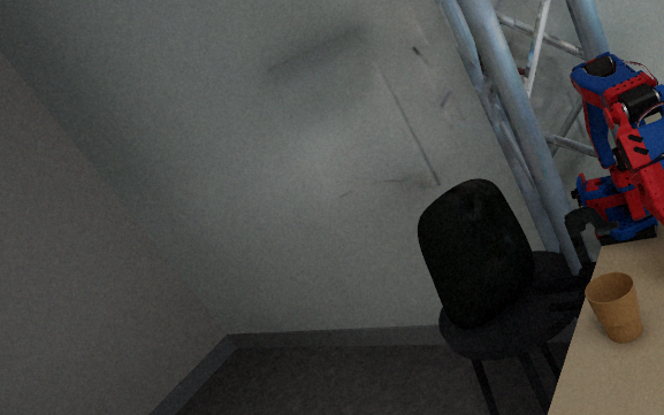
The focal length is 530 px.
measured distance the surface at (334, 174) to the light brown cup at (607, 306) = 132 centimeters
range the surface at (276, 414) to the surface at (532, 48) = 177 centimeters
the surface at (266, 238) minus the light brown cup at (607, 306) depth = 170 centimeters
